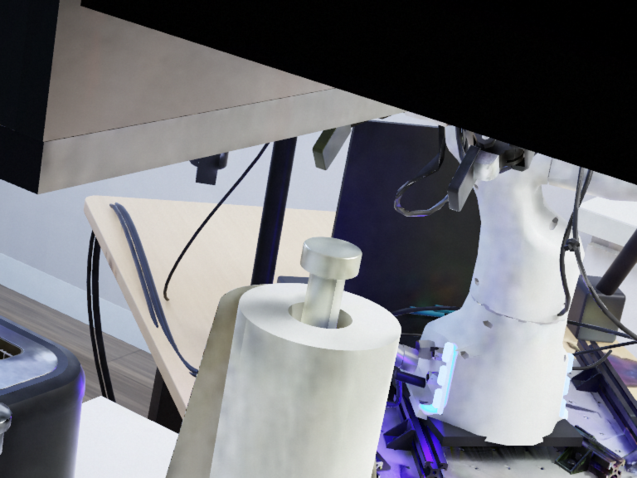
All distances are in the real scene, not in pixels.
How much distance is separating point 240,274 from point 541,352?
0.579m

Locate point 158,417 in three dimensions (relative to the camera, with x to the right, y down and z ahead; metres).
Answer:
(-0.247, 0.275, 2.308)

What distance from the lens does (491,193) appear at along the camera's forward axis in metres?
1.559

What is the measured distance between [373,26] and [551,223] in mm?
1185

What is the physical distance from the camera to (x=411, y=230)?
6.005ft

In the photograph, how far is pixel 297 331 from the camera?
88.5cm

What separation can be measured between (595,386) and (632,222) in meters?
0.496

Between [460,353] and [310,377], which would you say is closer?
[310,377]

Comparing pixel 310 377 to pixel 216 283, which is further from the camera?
pixel 216 283

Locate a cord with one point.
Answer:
(132, 249)

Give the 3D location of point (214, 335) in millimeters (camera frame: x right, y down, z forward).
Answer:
(-65, 60, 933)

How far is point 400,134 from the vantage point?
1.778 m

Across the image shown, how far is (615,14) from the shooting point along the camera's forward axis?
15.17 inches

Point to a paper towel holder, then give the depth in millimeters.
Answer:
(323, 278), 897 millimeters

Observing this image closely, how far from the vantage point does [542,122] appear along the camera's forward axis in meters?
0.402

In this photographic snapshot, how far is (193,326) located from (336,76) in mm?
1447

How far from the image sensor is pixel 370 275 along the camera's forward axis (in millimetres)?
1836

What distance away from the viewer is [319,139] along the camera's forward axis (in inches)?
37.46

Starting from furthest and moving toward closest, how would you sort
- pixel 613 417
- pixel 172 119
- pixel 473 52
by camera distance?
pixel 613 417 > pixel 172 119 > pixel 473 52
